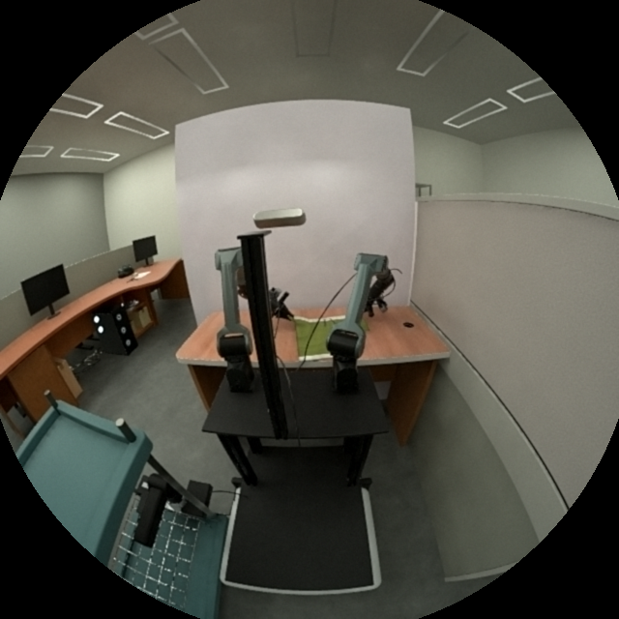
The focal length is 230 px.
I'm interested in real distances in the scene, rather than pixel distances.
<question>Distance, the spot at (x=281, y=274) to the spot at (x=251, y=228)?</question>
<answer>Around 10.7 in.</answer>
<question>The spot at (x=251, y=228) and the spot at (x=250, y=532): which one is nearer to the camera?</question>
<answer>The spot at (x=250, y=532).</answer>
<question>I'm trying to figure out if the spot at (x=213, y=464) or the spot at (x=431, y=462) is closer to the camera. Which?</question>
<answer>The spot at (x=431, y=462).</answer>
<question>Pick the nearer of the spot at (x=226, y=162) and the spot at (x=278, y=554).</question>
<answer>The spot at (x=278, y=554).</answer>
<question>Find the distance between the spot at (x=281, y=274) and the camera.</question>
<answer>Around 43.6 in.</answer>
